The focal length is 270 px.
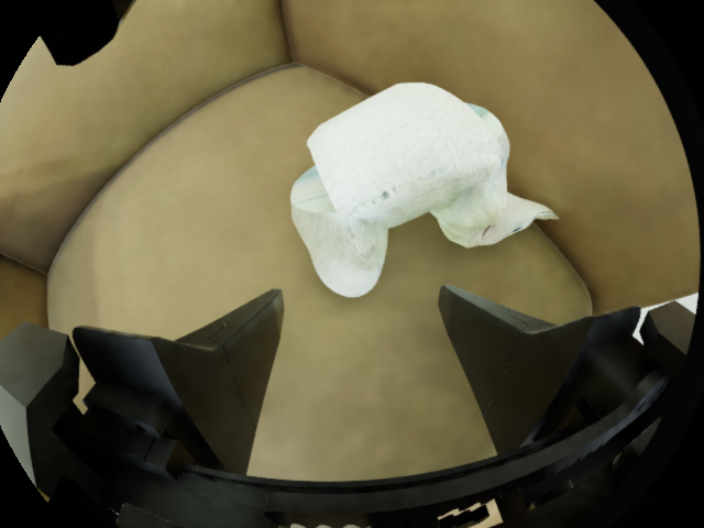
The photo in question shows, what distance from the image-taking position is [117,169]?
0.815ft

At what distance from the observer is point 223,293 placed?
0.543 feet

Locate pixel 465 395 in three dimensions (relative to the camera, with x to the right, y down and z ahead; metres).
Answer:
(0.071, 0.082, 0.143)

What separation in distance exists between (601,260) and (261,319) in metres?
0.254

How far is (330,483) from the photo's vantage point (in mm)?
36

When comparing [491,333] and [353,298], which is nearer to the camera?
[491,333]

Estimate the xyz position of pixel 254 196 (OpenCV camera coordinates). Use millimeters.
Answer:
(-75, -52, 192)

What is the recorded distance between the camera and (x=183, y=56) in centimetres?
20.5

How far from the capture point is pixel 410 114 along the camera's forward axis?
8.8cm

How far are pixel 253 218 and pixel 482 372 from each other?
0.173 metres

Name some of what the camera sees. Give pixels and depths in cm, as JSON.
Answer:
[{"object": "white cloth", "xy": [392, 141], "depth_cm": 8.6}]

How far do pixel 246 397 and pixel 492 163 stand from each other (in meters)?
0.116

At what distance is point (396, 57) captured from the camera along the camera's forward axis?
7.96 inches

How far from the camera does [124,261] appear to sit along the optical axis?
0.596 ft

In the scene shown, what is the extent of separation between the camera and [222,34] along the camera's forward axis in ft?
0.713

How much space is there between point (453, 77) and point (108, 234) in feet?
1.192

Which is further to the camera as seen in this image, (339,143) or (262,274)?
(262,274)

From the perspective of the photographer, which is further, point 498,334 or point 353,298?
point 353,298
